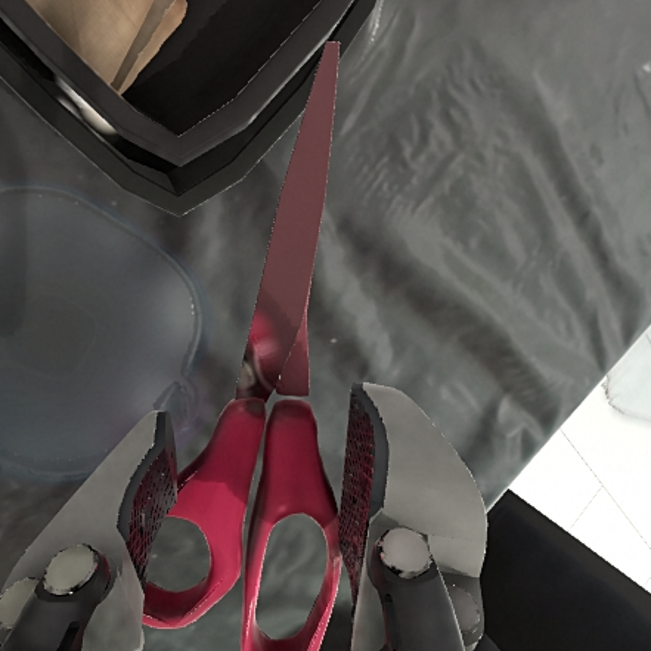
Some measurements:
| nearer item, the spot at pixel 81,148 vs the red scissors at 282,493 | the red scissors at 282,493 |
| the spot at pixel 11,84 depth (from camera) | 15.3 cm |
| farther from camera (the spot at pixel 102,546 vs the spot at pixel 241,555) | the spot at pixel 241,555 |
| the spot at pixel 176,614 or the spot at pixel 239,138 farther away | the spot at pixel 239,138 |
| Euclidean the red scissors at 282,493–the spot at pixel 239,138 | 16.5 cm |
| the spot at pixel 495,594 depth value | 39.6 cm |
